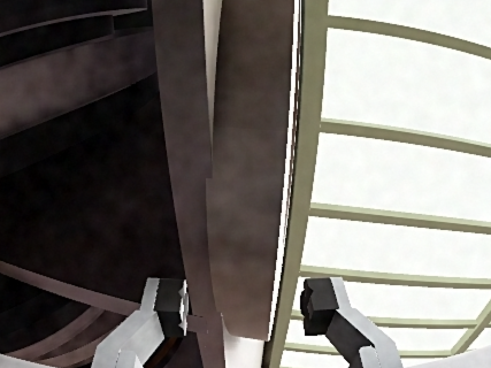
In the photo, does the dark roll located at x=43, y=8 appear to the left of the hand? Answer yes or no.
Yes.
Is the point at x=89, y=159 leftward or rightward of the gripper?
left
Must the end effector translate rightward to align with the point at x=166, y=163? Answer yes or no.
No.
